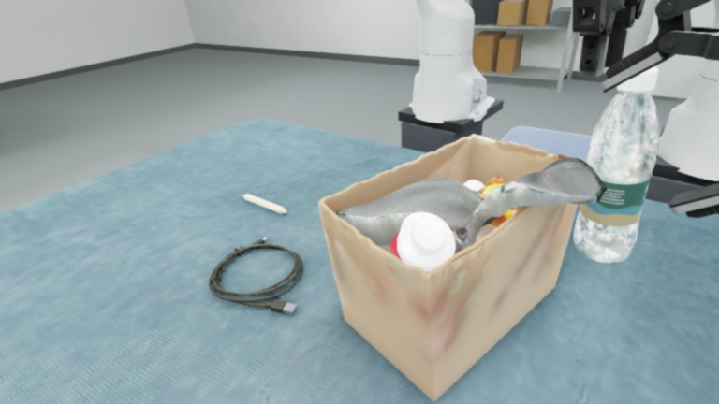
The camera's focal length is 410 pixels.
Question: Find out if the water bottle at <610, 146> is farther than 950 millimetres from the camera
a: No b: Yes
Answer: a

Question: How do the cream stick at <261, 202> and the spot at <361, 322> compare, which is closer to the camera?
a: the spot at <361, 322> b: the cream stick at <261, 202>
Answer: a

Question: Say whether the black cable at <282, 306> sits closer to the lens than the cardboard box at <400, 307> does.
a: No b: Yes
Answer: a

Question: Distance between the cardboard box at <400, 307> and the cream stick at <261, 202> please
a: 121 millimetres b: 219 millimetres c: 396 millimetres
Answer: c

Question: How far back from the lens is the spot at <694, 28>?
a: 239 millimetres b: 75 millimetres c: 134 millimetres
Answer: a

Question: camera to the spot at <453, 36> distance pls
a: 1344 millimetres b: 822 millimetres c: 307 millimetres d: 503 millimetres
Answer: b

